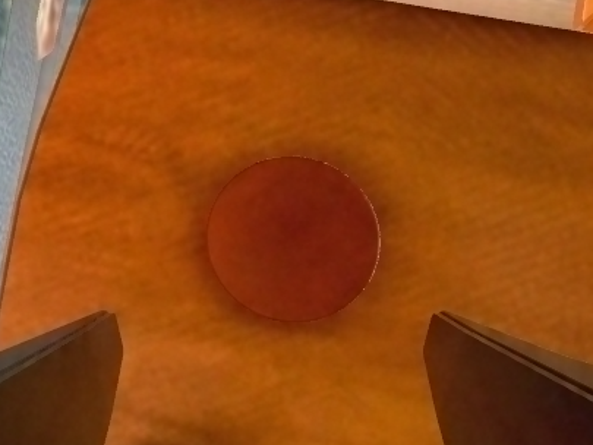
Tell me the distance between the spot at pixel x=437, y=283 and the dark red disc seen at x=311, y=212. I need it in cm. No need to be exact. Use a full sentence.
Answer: A string stretched from the spot at pixel x=437, y=283 to the dark red disc seen at x=311, y=212 would measure 4 cm.
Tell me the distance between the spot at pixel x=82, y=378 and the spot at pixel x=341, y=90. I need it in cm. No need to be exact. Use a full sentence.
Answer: A string stretched from the spot at pixel x=82, y=378 to the spot at pixel x=341, y=90 would measure 11 cm.
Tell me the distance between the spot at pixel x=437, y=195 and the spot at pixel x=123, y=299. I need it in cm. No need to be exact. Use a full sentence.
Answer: A string stretched from the spot at pixel x=437, y=195 to the spot at pixel x=123, y=299 would measure 9 cm.
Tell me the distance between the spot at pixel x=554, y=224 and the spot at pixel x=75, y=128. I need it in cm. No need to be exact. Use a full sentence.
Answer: A string stretched from the spot at pixel x=554, y=224 to the spot at pixel x=75, y=128 would measure 13 cm.
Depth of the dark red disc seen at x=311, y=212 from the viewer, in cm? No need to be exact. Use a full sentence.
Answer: As far as I can tell, the dark red disc seen at x=311, y=212 is 16 cm from the camera.
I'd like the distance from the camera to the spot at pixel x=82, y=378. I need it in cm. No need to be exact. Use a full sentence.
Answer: In this image, the depth of the spot at pixel x=82, y=378 is roughly 10 cm.
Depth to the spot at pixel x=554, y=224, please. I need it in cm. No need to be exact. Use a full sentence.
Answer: From the lens, the spot at pixel x=554, y=224 is about 18 cm away.
